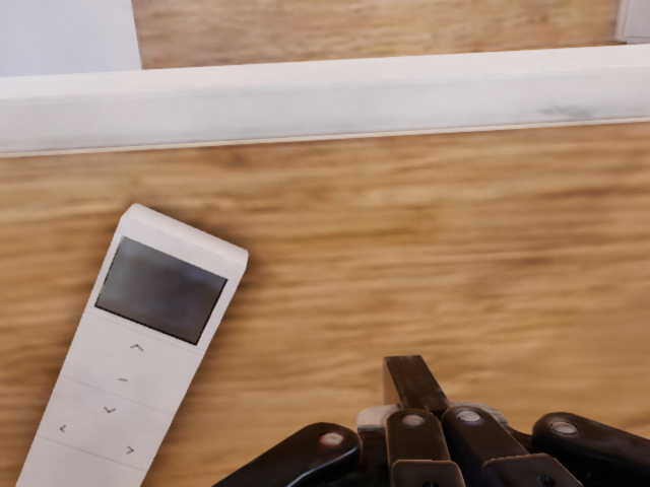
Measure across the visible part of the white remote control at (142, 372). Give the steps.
True size ≈ 4.0 cm
Edge pixels: (71, 342), (185, 391)
Size in the image = √((185 − 71)² + (391 − 342)²) = 124 px
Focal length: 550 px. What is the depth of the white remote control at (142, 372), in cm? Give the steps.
Distance from the camera = focal length × true size / size in the image = 550 × 4.0 / 124 = 17.7 cm
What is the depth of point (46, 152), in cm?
17.7
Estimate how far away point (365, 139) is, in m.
0.177
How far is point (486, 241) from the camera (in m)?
0.192
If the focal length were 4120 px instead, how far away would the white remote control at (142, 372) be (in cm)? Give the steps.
Distance from the camera = focal length × true size / size in the image = 4120 × 4.0 / 124 = 132.9 cm
